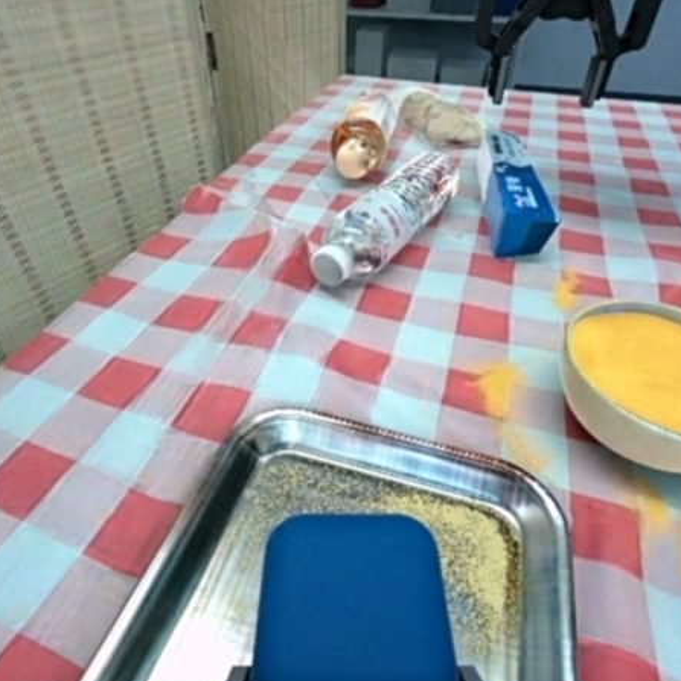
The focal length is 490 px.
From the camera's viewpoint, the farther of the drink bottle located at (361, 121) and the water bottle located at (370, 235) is the drink bottle.
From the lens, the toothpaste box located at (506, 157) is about 517 mm away.
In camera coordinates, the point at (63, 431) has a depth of 294 mm.
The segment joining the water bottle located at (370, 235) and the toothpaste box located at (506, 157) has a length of 228 mm.
